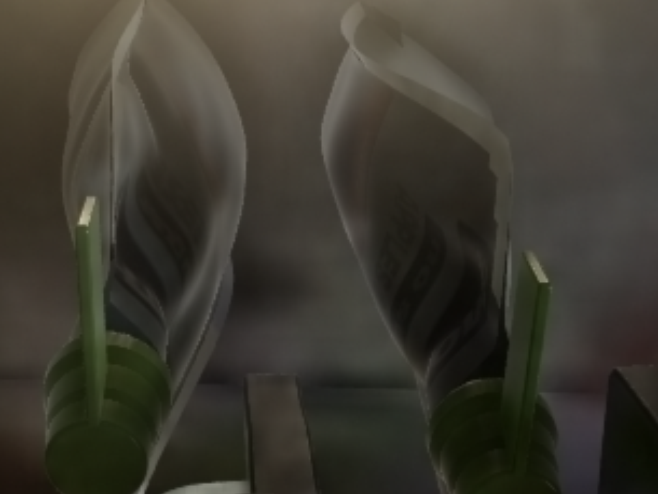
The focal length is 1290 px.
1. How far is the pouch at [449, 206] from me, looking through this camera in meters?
0.192
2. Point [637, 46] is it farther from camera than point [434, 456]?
yes
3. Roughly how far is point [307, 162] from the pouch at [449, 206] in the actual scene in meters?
0.096
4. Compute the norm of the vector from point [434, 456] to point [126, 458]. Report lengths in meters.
0.043
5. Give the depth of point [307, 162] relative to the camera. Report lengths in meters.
0.285
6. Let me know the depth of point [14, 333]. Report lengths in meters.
0.301
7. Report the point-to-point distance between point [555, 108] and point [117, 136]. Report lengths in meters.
0.142
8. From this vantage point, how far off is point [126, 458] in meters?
0.156
